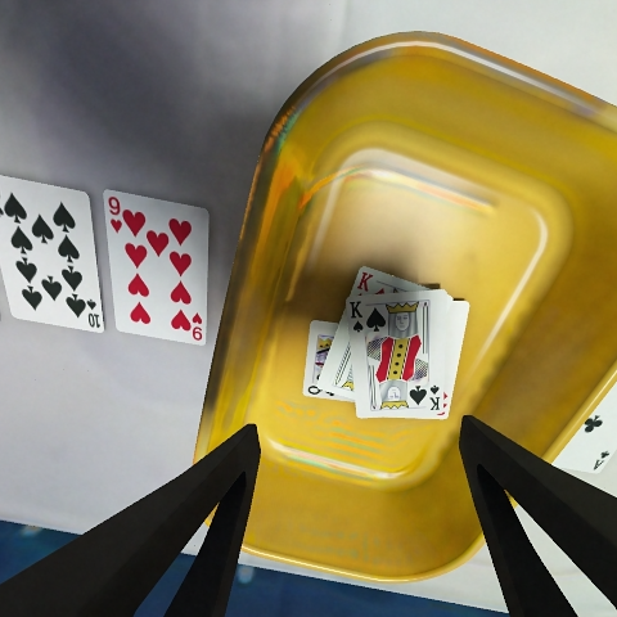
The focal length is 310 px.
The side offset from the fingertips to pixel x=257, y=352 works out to 6cm left.
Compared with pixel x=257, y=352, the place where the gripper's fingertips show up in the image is lower.
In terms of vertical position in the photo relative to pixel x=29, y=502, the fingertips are further up.
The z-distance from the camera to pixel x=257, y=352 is 18cm.
